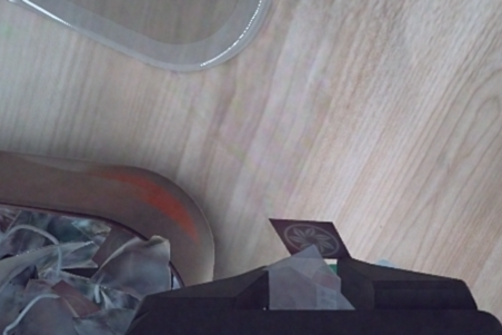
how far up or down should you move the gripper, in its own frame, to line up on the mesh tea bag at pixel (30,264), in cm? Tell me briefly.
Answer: Go 1.8 centimeters down.
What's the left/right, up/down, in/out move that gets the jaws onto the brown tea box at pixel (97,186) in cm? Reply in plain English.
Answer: Estimate: 8.7 centimeters to the left, 0.6 centimeters up and 7.4 centimeters forward.
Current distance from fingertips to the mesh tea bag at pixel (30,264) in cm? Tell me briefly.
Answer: 12.0 centimeters.
